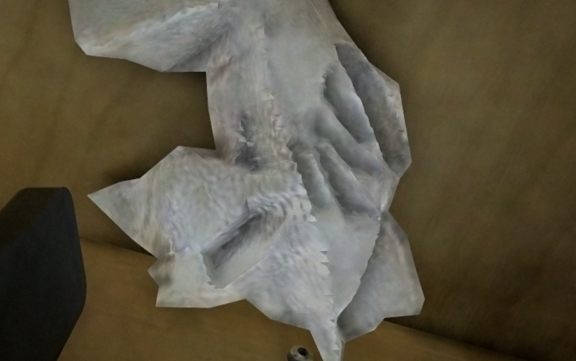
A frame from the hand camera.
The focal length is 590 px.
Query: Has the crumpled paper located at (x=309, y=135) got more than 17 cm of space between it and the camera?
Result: No
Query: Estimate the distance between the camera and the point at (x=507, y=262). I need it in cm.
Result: 18 cm
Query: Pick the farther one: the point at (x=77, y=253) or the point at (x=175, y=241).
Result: The point at (x=175, y=241)
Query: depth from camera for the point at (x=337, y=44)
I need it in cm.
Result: 13 cm
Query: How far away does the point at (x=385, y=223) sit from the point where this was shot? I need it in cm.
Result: 13 cm
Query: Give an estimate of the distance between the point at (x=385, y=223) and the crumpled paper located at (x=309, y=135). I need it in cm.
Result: 3 cm
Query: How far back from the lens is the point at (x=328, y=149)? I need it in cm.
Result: 12 cm
